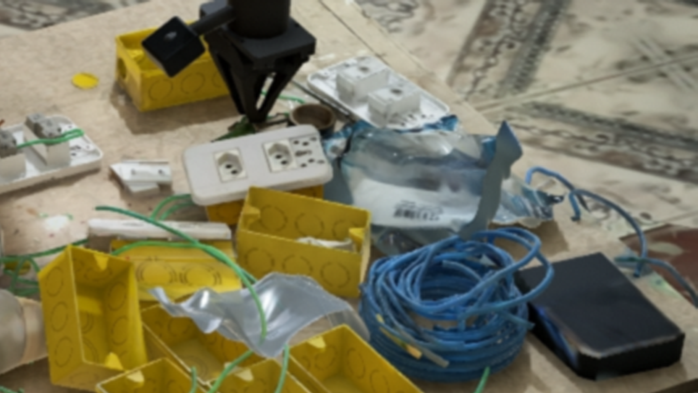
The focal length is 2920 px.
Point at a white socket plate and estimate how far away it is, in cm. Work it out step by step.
Pixel: (288, 162)
Endpoints: (186, 178), (326, 151)
Apparent span = √((326 - 186)² + (178 - 151)²) = 143 px
Physical span ≈ 12.5 cm
Distance from the camera = focal length · physical span / apparent span = 2920 · 12.5 / 143 = 255.2 cm
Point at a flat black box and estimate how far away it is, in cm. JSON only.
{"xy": [605, 314], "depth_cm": 242.8}
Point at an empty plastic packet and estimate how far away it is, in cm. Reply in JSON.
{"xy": [290, 308], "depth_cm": 237.3}
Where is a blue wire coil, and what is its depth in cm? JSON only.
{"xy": [479, 351], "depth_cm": 236.8}
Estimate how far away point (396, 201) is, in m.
2.510
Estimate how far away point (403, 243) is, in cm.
249.4
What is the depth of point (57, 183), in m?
2.586
